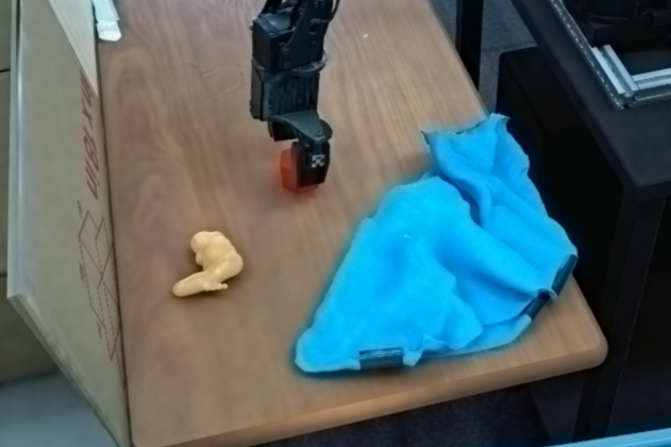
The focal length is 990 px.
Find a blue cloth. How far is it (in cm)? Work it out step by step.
Pixel: (425, 288)
Edges: (367, 218), (529, 324)
Size in pixels = √((529 - 367)² + (324 - 218)²) = 194 px
Real size ≈ 14.5 cm
Depth = focal length · real size / size in pixels = 990 · 14.5 / 194 = 74.0 cm
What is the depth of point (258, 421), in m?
0.672
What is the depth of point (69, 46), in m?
0.862
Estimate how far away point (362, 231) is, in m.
0.748
